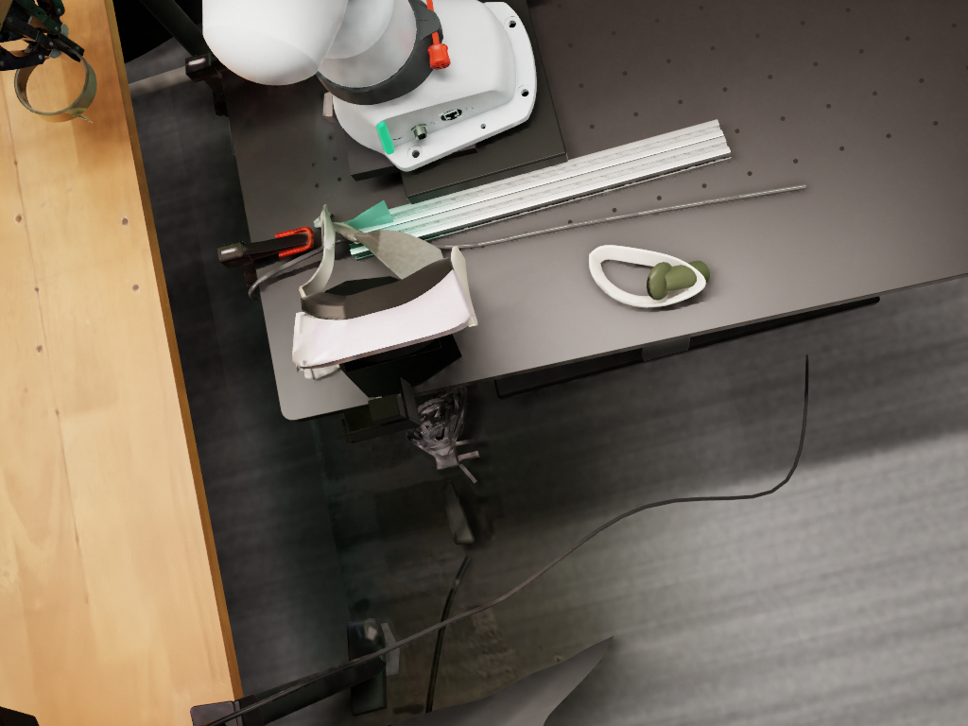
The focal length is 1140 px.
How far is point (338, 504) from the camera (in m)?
2.103
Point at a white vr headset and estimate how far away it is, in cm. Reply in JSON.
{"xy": [443, 310], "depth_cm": 107.3}
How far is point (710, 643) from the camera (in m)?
1.965
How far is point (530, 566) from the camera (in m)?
2.032
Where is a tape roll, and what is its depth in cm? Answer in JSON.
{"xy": [25, 72], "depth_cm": 124.9}
